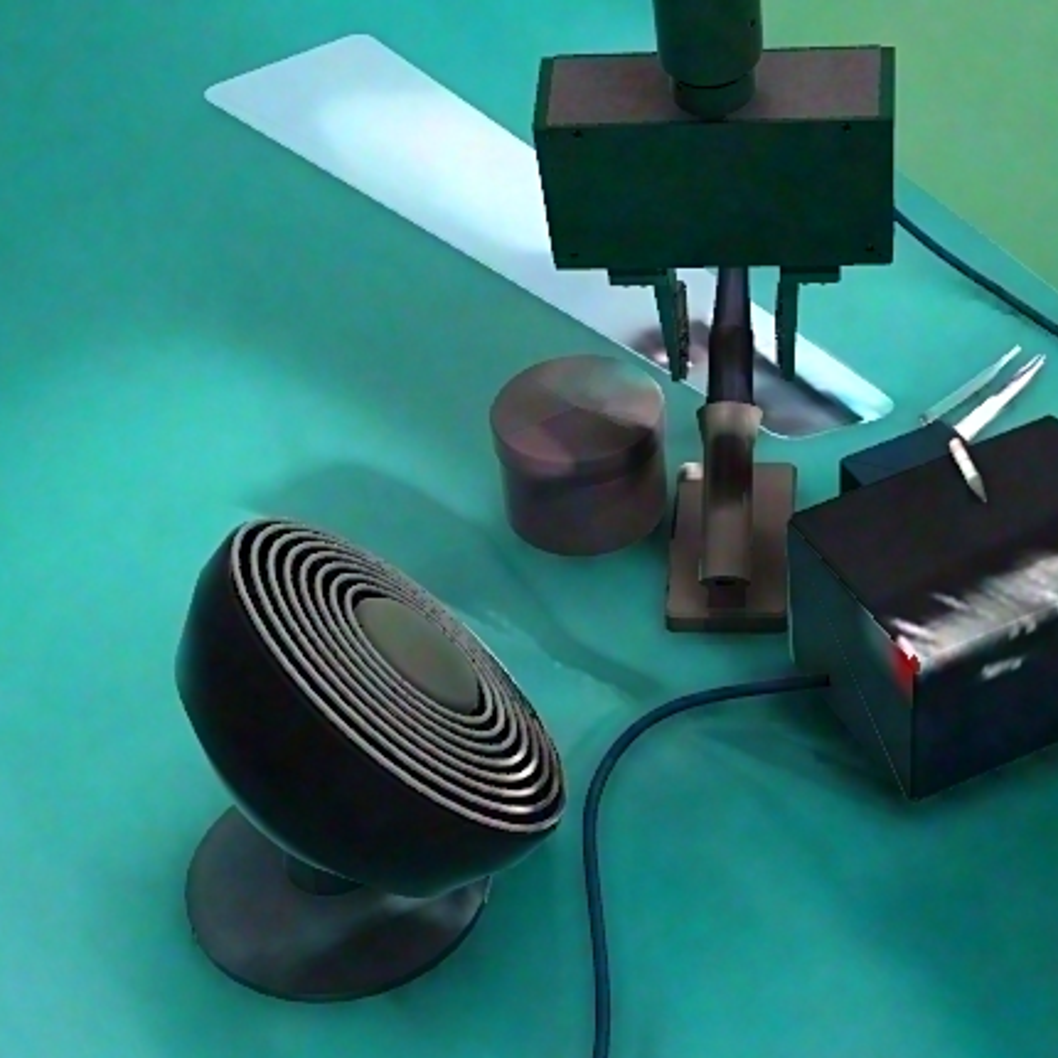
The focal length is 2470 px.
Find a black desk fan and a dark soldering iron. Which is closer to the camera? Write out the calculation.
Black desk fan: at (338, 855), depth ≈ 99.0 cm
Dark soldering iron: at (724, 382), depth ≈ 117.6 cm
Depths: 99.0 < 117.6
Answer: black desk fan
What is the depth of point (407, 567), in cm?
124.0
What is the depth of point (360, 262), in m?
1.43
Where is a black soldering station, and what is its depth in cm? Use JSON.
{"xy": [921, 623], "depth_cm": 103.5}
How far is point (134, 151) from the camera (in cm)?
154.6
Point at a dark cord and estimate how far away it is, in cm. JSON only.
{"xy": [946, 257], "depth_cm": 134.4}
